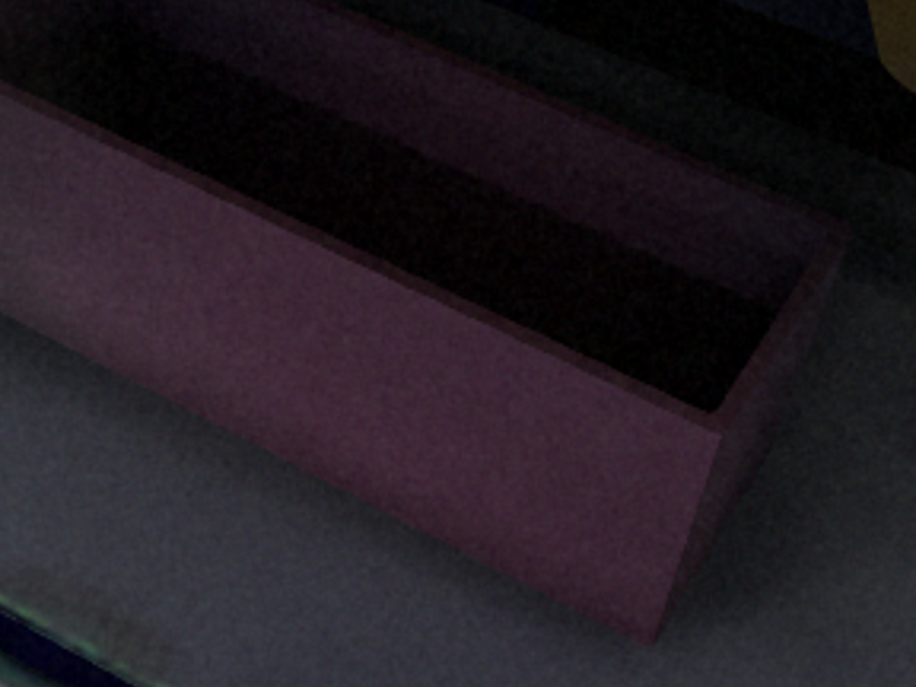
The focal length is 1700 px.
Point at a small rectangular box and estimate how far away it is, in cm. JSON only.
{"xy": [605, 402], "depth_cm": 15.6}
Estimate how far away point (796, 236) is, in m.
0.172
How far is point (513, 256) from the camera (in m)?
0.195
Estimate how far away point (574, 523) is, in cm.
17.0
